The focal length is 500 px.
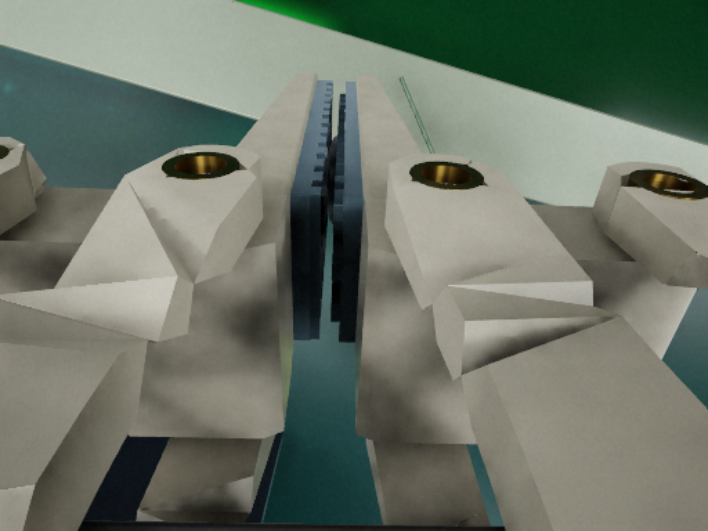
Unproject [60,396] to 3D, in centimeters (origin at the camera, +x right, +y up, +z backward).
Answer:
(-1.1, -0.5, -2.0)

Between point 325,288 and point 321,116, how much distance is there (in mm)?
156

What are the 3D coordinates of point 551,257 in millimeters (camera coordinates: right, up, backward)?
(12, 0, -30)

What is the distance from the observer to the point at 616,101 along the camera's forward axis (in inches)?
9.51

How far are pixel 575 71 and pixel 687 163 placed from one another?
0.215 ft

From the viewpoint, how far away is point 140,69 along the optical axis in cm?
21.3

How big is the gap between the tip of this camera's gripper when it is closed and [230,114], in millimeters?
134

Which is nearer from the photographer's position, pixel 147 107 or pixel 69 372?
pixel 69 372

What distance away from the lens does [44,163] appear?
0.217 meters

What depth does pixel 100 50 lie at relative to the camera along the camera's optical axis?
0.212 m

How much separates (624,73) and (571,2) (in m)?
0.042

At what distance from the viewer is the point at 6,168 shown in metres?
0.038

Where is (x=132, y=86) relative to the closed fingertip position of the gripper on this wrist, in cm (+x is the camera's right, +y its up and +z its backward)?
(-9.1, 5.0, -11.5)

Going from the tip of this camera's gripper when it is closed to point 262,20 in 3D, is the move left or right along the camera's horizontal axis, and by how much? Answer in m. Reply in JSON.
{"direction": "left", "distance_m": 0.035}

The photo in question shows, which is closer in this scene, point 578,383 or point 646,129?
point 578,383

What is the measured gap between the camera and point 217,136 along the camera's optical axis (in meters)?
0.218

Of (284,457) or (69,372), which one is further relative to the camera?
(284,457)

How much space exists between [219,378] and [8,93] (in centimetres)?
23.0

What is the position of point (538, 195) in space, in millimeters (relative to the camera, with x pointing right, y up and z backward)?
(82, 31, -224)

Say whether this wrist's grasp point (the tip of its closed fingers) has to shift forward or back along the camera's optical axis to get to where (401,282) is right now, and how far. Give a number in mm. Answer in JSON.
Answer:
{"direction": "back", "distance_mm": 59}

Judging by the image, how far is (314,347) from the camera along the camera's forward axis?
0.230m

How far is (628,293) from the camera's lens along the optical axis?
0.041 meters

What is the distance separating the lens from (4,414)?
19mm

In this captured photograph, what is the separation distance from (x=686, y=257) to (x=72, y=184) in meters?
0.237

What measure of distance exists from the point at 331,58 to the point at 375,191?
0.603ft
